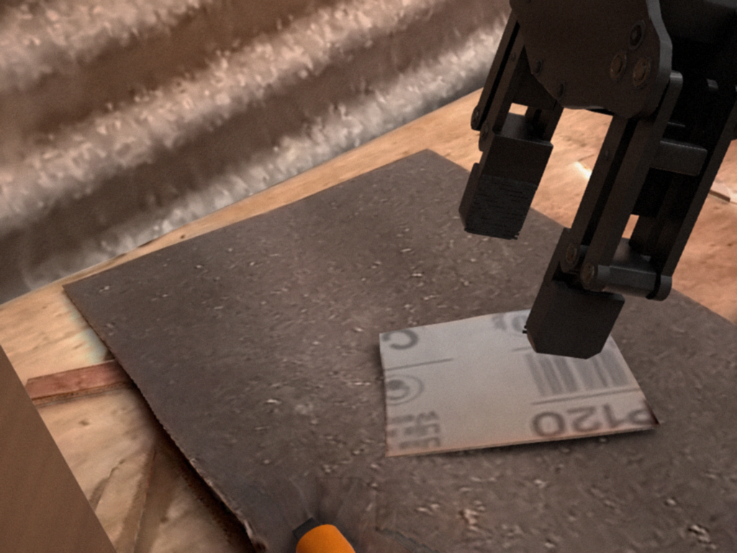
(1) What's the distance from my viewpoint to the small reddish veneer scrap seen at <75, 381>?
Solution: 34.6 centimetres
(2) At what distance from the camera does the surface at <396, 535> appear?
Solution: 24.8 centimetres
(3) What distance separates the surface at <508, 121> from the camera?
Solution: 27.5 centimetres
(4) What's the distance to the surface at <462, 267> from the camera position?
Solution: 37.9 centimetres
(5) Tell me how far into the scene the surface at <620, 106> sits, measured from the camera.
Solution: 19.5 centimetres
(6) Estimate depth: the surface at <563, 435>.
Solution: 28.1 centimetres
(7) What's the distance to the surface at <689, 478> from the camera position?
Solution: 27.0 centimetres
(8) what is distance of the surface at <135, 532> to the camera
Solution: 27.7 centimetres
